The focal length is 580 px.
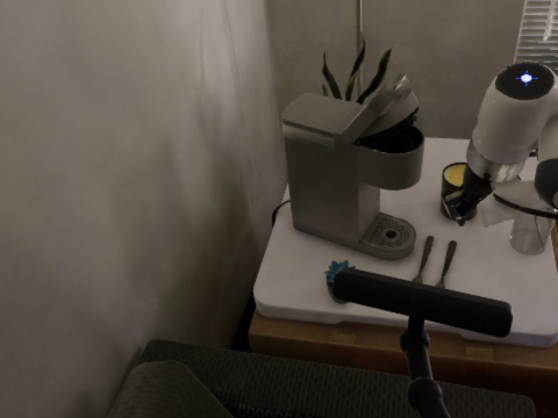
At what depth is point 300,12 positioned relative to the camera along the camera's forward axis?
5.838ft

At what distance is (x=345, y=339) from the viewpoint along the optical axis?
1121 millimetres

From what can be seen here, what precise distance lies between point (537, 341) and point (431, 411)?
0.624 metres

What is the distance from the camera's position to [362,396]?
1.037m

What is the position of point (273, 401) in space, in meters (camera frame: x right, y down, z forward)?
(-0.009, 0.346, 1.050)

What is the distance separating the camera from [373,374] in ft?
3.511

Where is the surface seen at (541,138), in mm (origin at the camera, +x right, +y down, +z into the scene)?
(356, -96, 778)

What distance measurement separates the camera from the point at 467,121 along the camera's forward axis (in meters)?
1.894

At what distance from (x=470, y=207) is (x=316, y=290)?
356 mm

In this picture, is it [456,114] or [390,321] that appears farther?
[456,114]

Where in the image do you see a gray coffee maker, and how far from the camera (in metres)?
(364, 138), 1.041 metres

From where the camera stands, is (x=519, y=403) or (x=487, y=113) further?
(x=519, y=403)

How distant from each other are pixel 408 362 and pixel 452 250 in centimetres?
67.3

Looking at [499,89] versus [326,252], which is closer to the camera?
[499,89]

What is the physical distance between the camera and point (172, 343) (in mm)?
1172

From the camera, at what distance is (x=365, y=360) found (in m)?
1.133

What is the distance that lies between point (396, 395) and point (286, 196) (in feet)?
1.792

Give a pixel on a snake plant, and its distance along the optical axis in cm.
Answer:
(363, 96), 139.9 cm

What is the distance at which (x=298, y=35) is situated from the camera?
6.011ft
